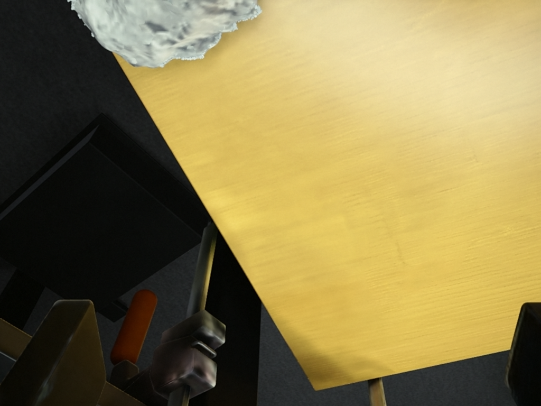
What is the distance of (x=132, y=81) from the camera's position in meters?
0.344

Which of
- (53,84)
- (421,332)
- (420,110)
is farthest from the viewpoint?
(53,84)

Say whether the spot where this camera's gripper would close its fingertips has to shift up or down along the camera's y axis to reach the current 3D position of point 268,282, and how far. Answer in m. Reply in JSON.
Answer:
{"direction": "down", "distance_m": 0.049}

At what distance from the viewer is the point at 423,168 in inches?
14.97

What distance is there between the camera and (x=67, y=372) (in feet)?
0.288

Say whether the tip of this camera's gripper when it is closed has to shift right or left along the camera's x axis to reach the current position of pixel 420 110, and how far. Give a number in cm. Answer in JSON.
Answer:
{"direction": "right", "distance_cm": 9.8}

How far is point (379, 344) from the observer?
0.503m

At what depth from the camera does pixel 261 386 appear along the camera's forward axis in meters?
1.796

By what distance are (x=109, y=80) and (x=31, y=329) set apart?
96.2 cm

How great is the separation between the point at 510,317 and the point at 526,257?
0.251ft

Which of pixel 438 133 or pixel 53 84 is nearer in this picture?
pixel 438 133

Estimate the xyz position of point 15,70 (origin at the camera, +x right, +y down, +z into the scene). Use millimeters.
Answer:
(-570, -296, 1116)

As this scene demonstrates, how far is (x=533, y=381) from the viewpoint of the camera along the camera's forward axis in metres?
0.095

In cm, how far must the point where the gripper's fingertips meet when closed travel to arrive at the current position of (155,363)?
24.7

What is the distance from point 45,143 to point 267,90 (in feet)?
3.407

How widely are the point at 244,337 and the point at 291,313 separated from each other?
0.305 feet

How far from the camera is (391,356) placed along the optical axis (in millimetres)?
514

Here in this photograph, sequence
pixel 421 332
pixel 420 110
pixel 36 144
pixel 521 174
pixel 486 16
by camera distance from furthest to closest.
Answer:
pixel 36 144 → pixel 421 332 → pixel 521 174 → pixel 420 110 → pixel 486 16

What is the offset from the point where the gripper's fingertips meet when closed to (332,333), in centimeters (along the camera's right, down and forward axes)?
(5.3, 10.6, 37.9)

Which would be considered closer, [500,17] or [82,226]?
[500,17]

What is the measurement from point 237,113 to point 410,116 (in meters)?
0.123

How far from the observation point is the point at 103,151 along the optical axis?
3.564 feet

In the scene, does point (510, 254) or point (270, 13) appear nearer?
point (270, 13)

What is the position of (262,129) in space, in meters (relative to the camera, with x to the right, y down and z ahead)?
(-0.006, -0.054, 0.364)

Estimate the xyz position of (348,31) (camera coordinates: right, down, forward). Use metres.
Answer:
(0.050, -0.110, 0.321)

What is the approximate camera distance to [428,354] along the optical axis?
1.676 ft

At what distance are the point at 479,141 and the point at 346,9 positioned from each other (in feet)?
0.460
